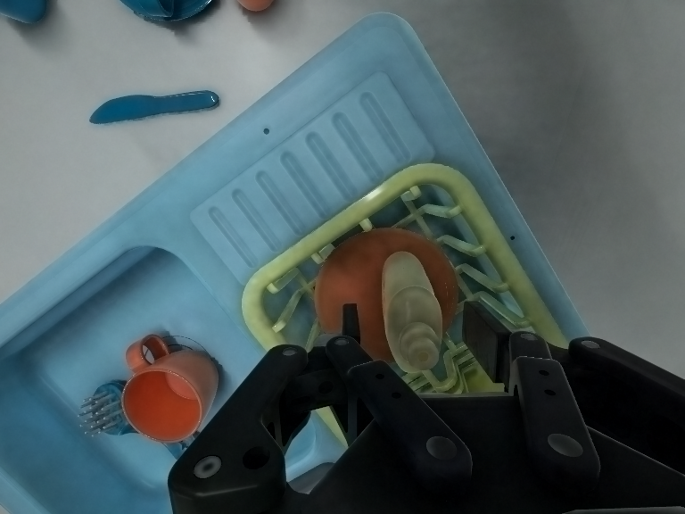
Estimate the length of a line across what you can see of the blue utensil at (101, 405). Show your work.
Physical span ≈ 3.7 cm
Endpoints: (96, 389), (111, 434)
Span in pixels = √((111 − 96)² + (434 − 389)²) = 47 px
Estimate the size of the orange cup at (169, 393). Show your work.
Physical span ≈ 5.6 cm
Endpoints: (131, 378), (209, 409)
Span in pixels = √((209 − 131)² + (409 − 378)²) = 84 px
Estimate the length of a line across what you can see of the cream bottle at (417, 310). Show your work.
Physical span ≈ 3.0 cm
Endpoints: (383, 315), (440, 308)
Span in pixels = √((440 − 383)² + (315 − 308)²) = 57 px
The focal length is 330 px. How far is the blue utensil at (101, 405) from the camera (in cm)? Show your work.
Distance = focal length × physical span / span in pixels = 330 × 3.7 / 47 = 26.0 cm
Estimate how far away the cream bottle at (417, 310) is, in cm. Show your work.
Distance = focal length × physical span / span in pixels = 330 × 3.0 / 57 = 17.4 cm
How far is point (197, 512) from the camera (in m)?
0.066
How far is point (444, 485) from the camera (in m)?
0.063
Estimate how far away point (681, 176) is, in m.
0.265
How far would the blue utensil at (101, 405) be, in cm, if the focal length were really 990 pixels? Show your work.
Distance = focal length × physical span / span in pixels = 990 × 3.7 / 47 = 77.9 cm
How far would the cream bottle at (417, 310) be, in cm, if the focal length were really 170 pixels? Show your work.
Distance = focal length × physical span / span in pixels = 170 × 3.0 / 57 = 8.9 cm
